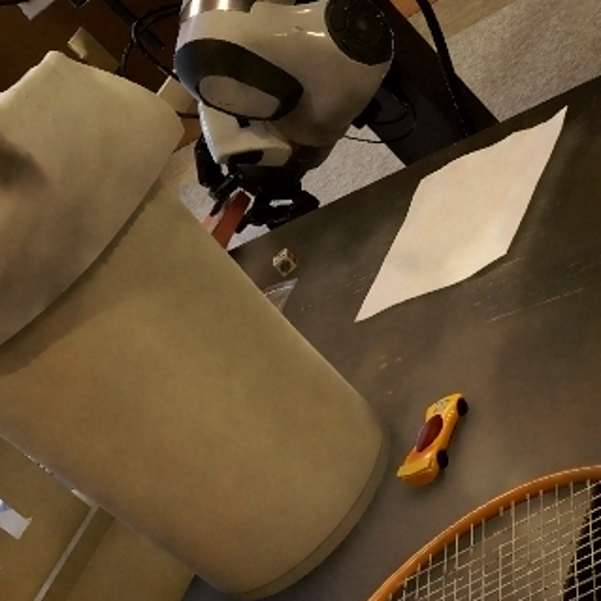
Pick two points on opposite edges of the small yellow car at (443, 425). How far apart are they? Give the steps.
Real span ≈ 6.7 cm
Edge pixels: (414, 485), (459, 393)
Span in pixels = √((459 − 414)² + (485 − 393)²) = 102 px
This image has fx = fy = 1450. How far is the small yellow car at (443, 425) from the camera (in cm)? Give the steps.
Distance from the camera = focal length × real span ÷ span in pixels = 1450 × 6.7 ÷ 102 = 95.2 cm
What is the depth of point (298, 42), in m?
1.20
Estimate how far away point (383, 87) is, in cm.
140.4
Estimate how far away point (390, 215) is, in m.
1.24
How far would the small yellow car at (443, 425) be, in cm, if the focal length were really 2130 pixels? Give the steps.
Distance from the camera = focal length × real span ÷ span in pixels = 2130 × 6.7 ÷ 102 = 139.9 cm
